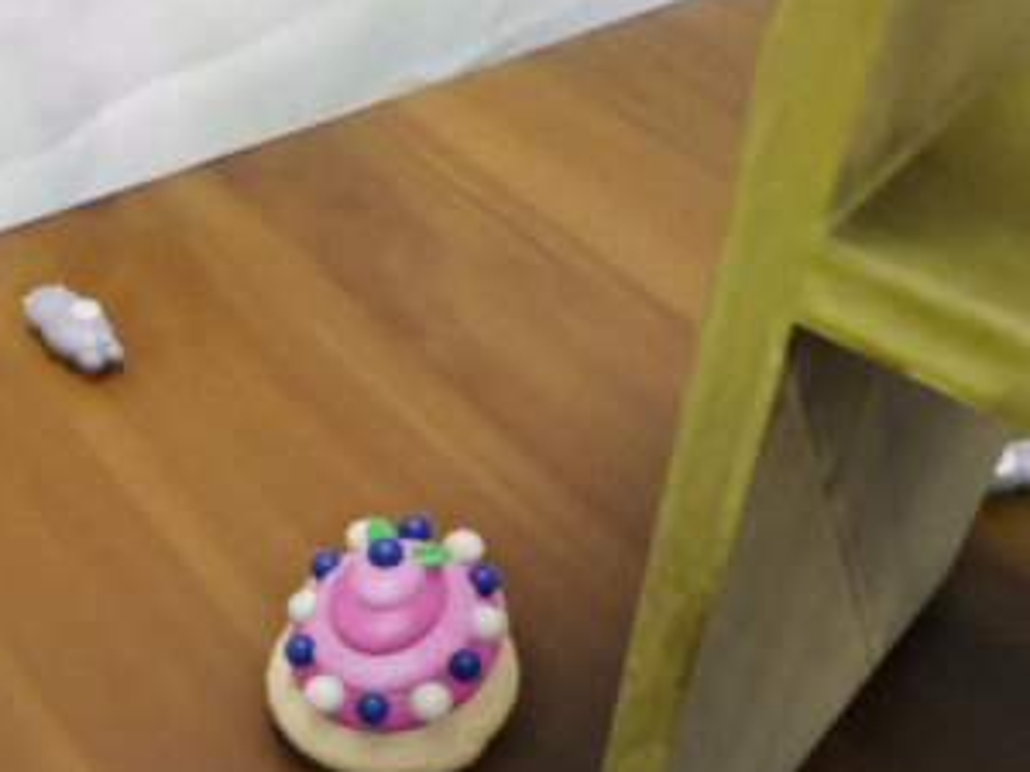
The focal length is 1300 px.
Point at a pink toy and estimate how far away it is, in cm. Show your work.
Pixel: (427, 619)
Endpoints: (274, 646), (514, 646)
Size in the image = 514 - 274 = 240 px
Actual size ≈ 5.0 cm
Depth = focal length · actual size / size in the image = 1300 · 5.0 / 240 = 27.1 cm
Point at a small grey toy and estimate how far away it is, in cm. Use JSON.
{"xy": [56, 320], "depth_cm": 33.9}
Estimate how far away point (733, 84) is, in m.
0.465
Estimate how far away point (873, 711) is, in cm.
28.3
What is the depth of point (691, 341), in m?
0.366
